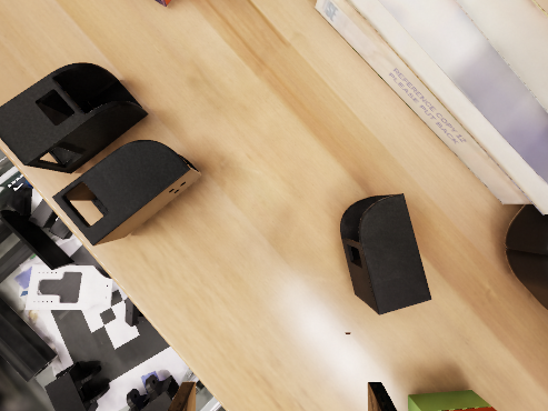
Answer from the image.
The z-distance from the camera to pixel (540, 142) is 0.188 m.
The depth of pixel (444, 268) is 0.247 m.
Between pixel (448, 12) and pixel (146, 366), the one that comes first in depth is pixel (448, 12).
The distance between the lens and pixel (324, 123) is 0.232 m.
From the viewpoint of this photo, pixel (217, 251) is 0.227 m away.
